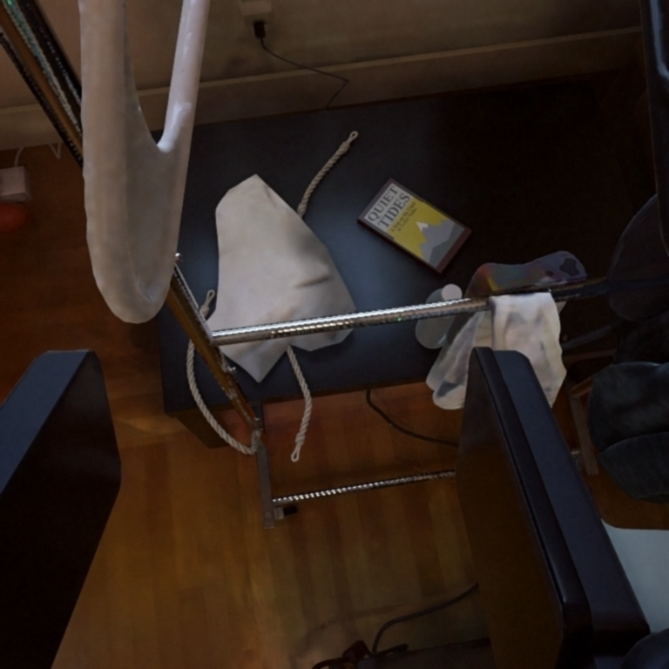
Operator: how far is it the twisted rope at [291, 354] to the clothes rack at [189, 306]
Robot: 533 millimetres
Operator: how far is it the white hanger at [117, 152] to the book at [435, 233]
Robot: 1115 millimetres
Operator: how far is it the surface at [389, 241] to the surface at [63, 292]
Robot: 913 millimetres
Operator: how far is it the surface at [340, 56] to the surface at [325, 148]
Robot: 565 millimetres
